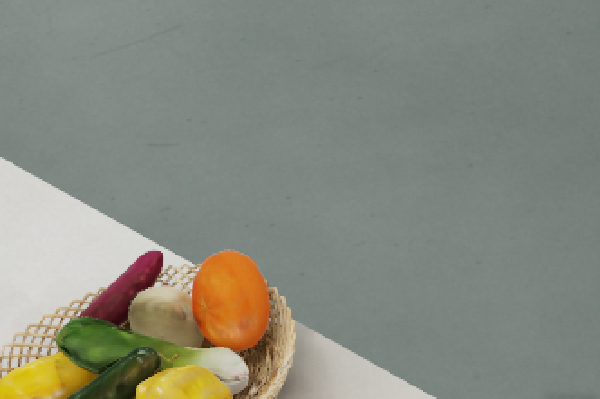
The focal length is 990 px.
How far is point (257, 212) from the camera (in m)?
2.41
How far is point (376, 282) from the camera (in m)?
2.11
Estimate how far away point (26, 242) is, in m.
1.23
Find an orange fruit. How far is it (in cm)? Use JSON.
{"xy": [225, 316], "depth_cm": 92.5}
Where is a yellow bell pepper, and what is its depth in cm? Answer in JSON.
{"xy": [192, 392], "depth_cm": 85.3}
